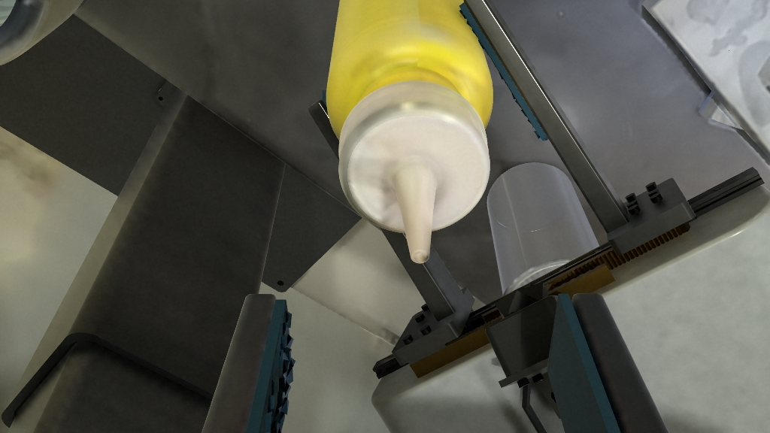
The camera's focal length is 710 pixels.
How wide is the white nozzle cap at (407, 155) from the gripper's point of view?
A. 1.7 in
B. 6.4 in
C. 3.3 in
A
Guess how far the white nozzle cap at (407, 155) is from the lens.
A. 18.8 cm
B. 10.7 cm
A
